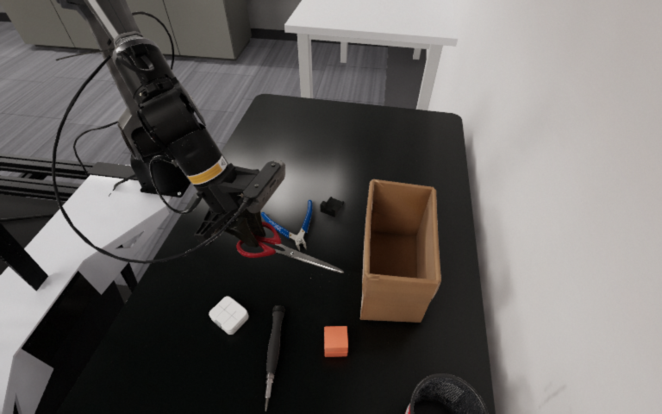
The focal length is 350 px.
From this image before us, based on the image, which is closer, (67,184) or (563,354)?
(563,354)

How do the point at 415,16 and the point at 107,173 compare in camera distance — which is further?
the point at 415,16

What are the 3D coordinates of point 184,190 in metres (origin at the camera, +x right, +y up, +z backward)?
(-0.315, 0.036, -0.761)

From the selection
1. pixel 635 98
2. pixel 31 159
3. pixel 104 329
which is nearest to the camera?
pixel 635 98

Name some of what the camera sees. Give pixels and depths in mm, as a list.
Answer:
- red handled scissors [266,253]: 558 mm
- orange block [334,346]: 523 mm
- blue handled cutting pliers [287,234]: 695 mm
- black mesh pen holder [429,382]: 441 mm
- white rounded case [227,321]: 564 mm
- black screwdriver [276,338]: 547 mm

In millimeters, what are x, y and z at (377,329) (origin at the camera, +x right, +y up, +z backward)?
(75, -198, -575)

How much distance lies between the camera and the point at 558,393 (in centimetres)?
40.6

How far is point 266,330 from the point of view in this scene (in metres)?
0.57

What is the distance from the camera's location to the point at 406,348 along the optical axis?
55.4 centimetres

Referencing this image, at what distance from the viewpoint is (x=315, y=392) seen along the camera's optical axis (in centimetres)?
51.1

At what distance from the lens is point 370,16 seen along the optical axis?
1520 millimetres

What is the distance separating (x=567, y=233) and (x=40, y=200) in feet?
3.31

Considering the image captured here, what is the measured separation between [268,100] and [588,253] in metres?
0.88

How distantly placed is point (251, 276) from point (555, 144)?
52.4cm

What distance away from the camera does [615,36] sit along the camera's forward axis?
39.3cm

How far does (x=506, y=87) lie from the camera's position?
2.423ft

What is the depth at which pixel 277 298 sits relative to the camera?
611mm

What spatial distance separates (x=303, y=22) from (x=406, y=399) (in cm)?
143.4
